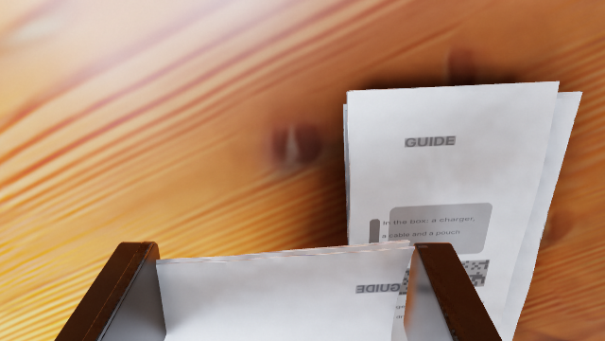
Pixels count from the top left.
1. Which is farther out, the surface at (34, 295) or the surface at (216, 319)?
That would be the surface at (34, 295).
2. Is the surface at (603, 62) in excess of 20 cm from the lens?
No.
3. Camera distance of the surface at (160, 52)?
Roughly 13.2 cm from the viewpoint.
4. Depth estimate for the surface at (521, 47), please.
The surface at (521, 47) sits about 13.2 cm away.
